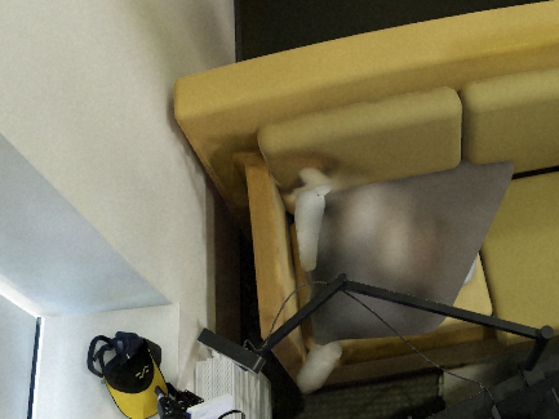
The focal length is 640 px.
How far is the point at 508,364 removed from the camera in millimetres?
2201

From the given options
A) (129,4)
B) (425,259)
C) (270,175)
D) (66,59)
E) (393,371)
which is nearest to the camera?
(66,59)

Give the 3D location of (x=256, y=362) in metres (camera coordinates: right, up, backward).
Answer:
(-0.043, -0.297, -1.217)

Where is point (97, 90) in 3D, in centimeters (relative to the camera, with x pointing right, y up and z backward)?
(-42.3, 28.6, -145.6)

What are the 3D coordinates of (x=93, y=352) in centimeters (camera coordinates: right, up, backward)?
(-51.1, -39.2, -167.9)

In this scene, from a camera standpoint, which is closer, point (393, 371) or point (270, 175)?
point (270, 175)

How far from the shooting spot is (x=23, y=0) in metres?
1.162

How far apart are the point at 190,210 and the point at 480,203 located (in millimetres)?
919

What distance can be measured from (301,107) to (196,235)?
53.2 cm

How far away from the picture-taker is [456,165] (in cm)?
203.1

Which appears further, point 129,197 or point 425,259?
point 425,259

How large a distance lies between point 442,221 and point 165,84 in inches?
37.64

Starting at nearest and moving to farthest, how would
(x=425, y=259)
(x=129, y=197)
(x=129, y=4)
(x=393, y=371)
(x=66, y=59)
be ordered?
(x=66, y=59)
(x=129, y=197)
(x=129, y=4)
(x=425, y=259)
(x=393, y=371)

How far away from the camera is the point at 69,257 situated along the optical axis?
1.461 meters

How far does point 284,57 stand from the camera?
73.44 inches

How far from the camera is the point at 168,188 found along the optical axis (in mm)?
1846

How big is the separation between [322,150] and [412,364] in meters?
0.829

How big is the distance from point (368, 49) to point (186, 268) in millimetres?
840

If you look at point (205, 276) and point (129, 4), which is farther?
point (205, 276)

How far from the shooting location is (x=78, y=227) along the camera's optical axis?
4.388 ft

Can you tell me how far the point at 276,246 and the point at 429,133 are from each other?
1.848 ft

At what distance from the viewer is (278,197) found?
2109mm

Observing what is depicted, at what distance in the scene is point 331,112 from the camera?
1852 millimetres
